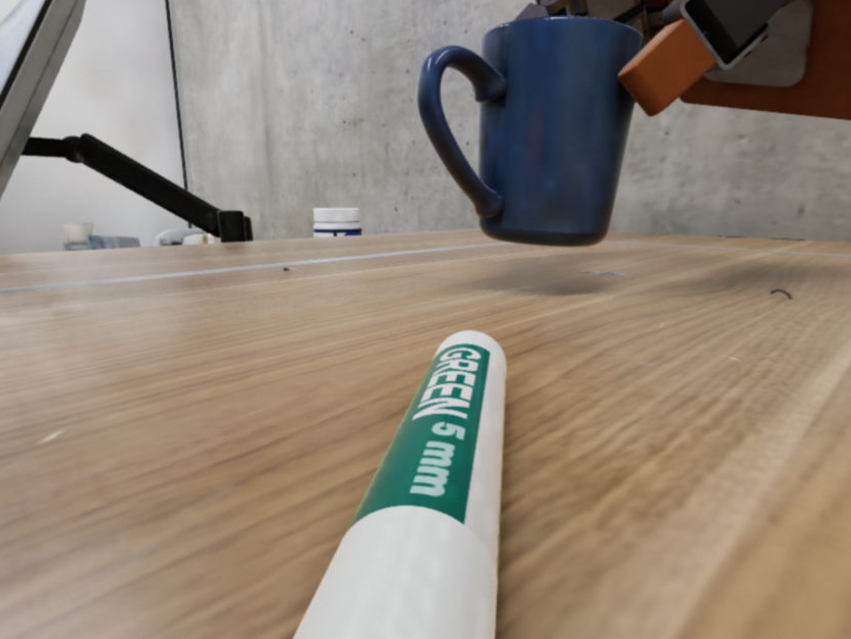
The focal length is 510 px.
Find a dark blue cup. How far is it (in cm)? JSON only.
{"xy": [535, 101], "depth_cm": 24.0}
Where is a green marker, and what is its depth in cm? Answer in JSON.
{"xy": [430, 491], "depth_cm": 5.6}
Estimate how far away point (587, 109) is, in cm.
23.9
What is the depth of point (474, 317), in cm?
22.3
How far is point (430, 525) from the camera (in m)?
0.05
